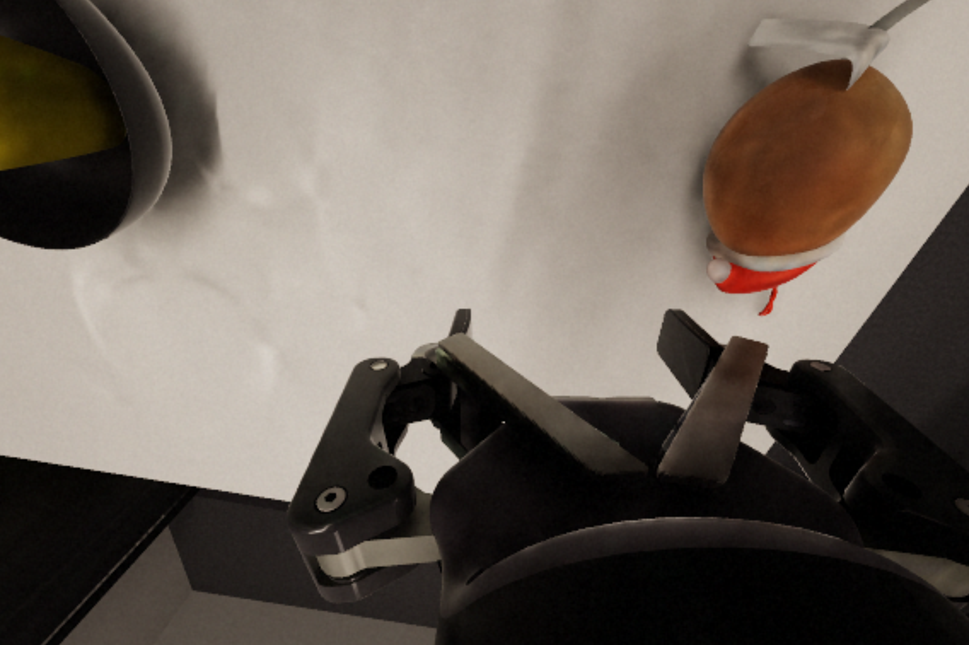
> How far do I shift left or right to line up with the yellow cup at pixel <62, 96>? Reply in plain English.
Should be 293 mm to the left.
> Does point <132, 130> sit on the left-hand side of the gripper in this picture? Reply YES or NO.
YES
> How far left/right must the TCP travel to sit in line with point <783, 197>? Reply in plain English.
Close to 124 mm to the right.
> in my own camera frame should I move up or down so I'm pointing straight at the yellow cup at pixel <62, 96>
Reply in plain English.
Up, in the image.
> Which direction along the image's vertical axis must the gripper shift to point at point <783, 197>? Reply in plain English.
Direction: up.
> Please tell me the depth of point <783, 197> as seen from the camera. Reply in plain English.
Approximately 196 mm.
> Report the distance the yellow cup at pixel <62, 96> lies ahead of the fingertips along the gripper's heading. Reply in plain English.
Roughly 95 mm.
